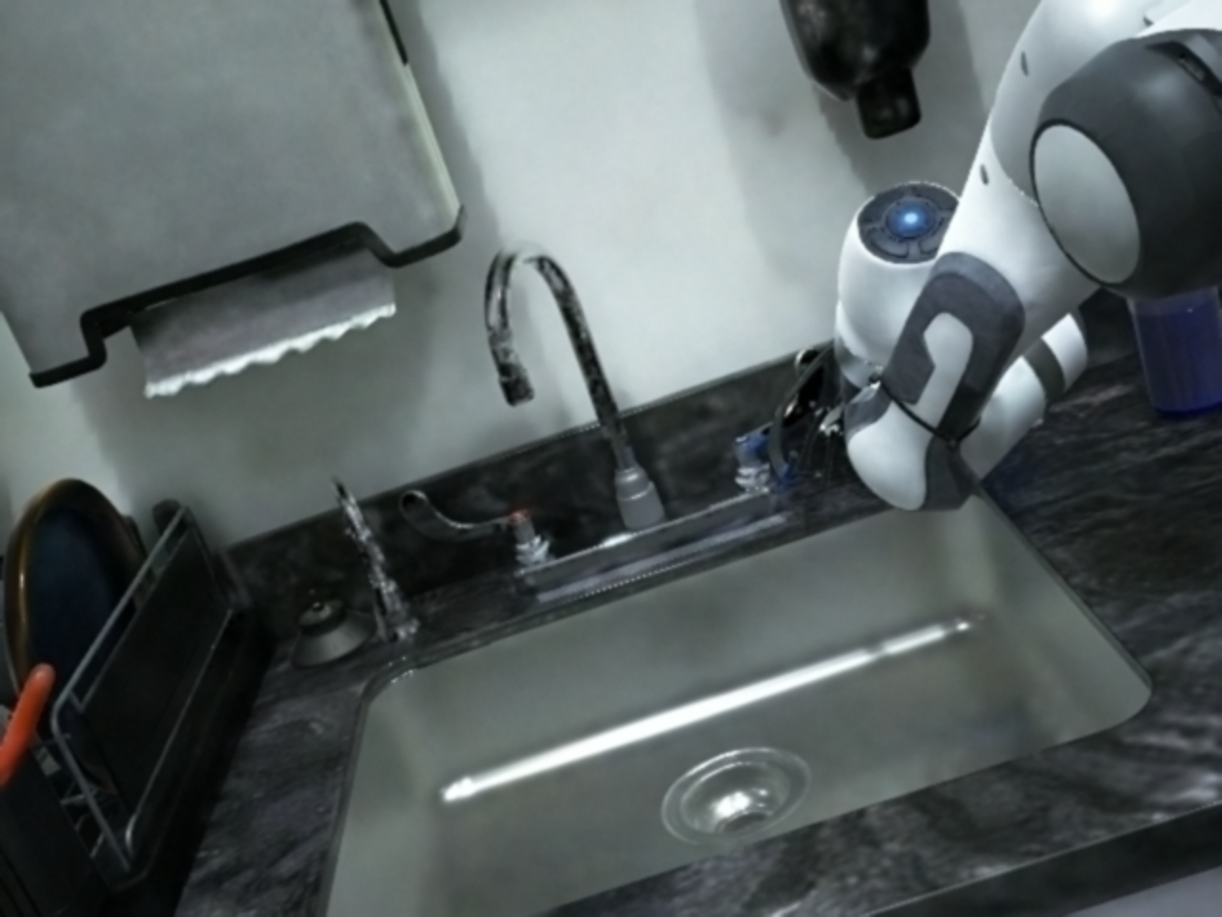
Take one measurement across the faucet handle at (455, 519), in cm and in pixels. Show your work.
Physical size ≈ 12.0 cm
Endpoints: (401, 510), (534, 534)
Apparent size = √((534 - 401)² + (534 - 510)²) = 135 px
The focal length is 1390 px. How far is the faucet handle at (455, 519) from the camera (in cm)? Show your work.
Distance from the camera = focal length · physical size / apparent size = 1390 · 12.0 / 135 = 123.6 cm
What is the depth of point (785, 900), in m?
0.74
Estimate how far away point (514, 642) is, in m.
1.18
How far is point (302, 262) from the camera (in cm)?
103.8
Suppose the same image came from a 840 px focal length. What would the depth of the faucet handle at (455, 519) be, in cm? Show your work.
Distance from the camera = focal length · physical size / apparent size = 840 · 12.0 / 135 = 74.7 cm
